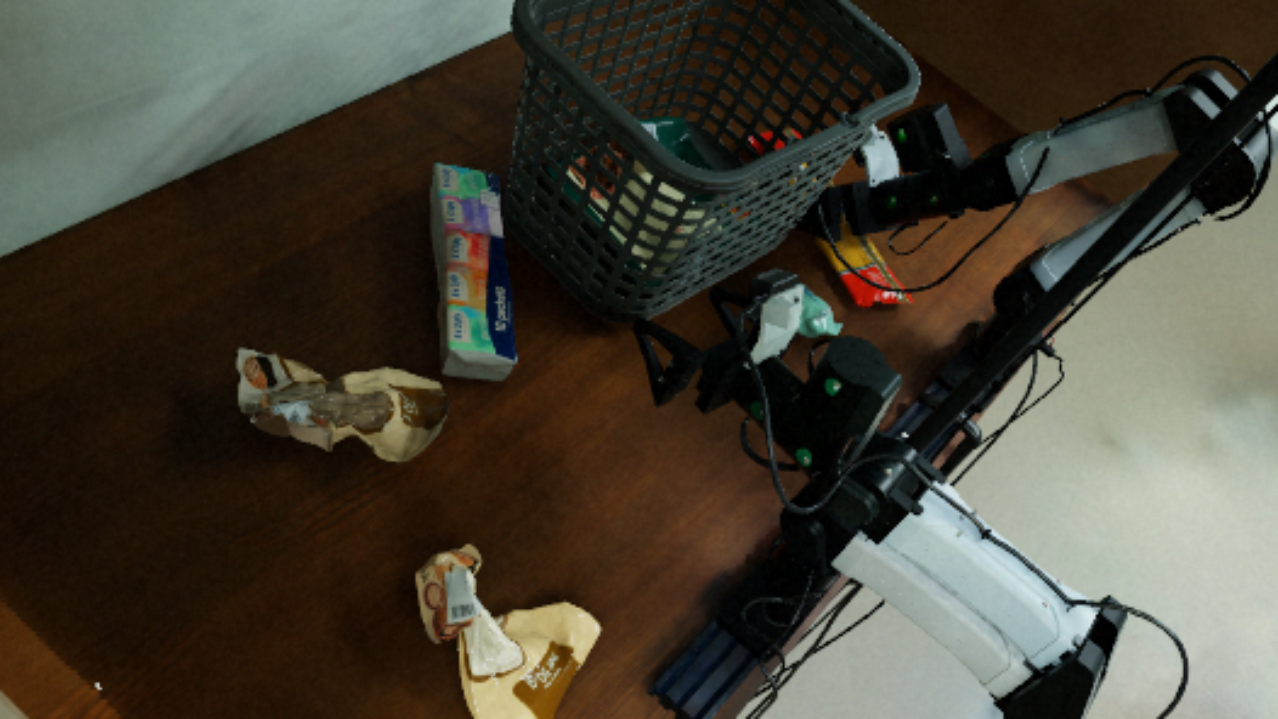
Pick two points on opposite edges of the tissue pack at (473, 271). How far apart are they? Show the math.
Real size ~ 7.4 cm
Edge pixels: (437, 274), (507, 269)
Size in the image = sqrt((507 - 437)**2 + (274 - 269)**2) = 70 px
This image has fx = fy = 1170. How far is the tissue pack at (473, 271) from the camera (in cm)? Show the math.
Distance = focal length * real size / size in the image = 1170 * 7.4 / 70 = 123.7 cm
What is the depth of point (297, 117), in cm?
134.0
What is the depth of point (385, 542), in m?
1.084
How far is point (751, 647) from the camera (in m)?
1.115
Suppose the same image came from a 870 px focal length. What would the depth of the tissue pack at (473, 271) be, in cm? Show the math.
Distance = focal length * real size / size in the image = 870 * 7.4 / 70 = 92.0 cm
